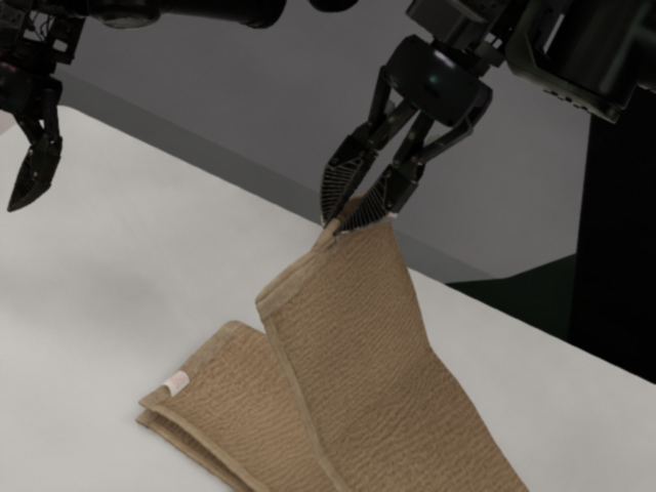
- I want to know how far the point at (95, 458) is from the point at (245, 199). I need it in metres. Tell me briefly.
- Around 0.42m, point to point.
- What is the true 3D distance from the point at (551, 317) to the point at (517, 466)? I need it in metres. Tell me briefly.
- 0.84m or so.
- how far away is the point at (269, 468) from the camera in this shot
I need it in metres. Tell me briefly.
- Around 1.89m.
